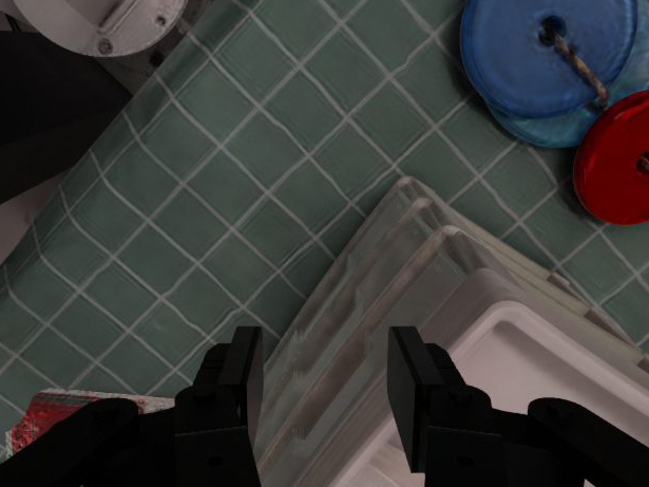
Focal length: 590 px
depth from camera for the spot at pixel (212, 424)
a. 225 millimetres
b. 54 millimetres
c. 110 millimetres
c. 110 millimetres
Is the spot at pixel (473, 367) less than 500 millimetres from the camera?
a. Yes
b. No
a. Yes
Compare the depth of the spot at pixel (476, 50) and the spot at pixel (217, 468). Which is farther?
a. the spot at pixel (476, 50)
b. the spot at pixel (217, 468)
a. the spot at pixel (476, 50)
